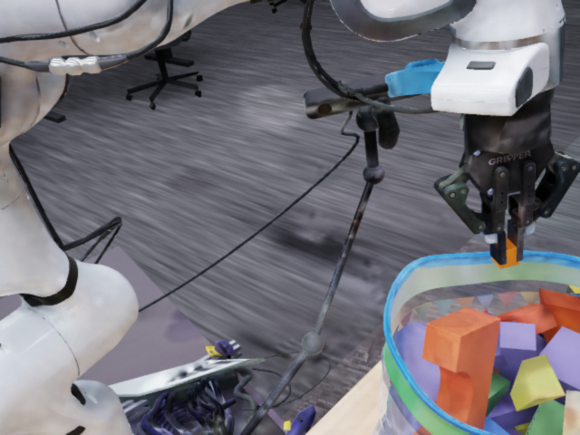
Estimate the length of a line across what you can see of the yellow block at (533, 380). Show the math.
True size ≈ 4.4 cm
Endpoints: (512, 388), (555, 374)
Size in pixels = √((555 - 512)² + (388 - 374)²) = 45 px
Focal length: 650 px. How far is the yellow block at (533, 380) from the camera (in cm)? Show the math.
Distance from the camera = focal length · true size / size in pixels = 650 · 4.4 / 45 = 63.6 cm
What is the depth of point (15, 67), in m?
0.564
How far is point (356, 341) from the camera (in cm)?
246.0
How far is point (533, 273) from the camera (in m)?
0.759
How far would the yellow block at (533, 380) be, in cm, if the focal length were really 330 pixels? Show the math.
Distance from the camera = focal length · true size / size in pixels = 330 · 4.4 / 45 = 32.3 cm
